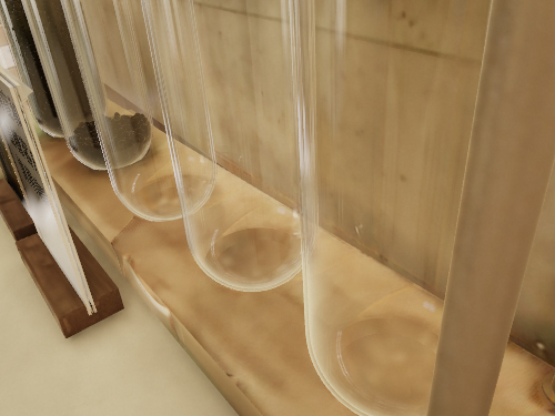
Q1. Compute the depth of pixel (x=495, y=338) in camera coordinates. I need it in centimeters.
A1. 14.9 centimeters

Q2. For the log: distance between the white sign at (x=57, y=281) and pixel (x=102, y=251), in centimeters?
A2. 7.1 centimeters

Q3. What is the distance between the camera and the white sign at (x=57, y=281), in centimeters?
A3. 39.7 centimeters

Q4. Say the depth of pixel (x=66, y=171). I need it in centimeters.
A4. 54.2 centimeters

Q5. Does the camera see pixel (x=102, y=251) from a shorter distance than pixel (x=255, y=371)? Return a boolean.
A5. False

